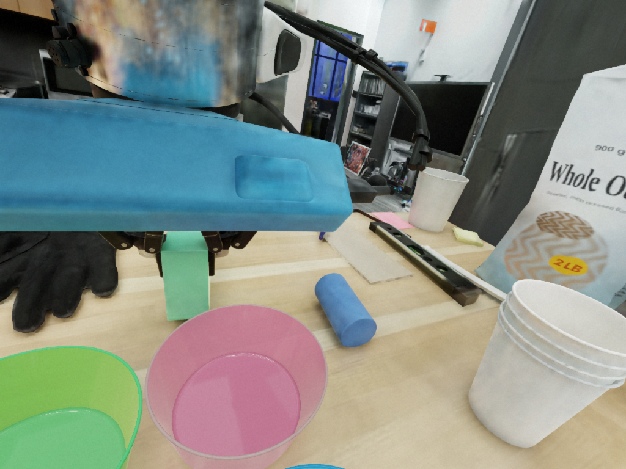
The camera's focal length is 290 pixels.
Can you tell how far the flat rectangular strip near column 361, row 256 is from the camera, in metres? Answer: 0.462 m
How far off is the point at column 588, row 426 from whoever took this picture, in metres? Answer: 0.253 m
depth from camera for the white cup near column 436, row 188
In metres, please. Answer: 0.570 m
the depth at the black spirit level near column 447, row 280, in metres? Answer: 0.407 m
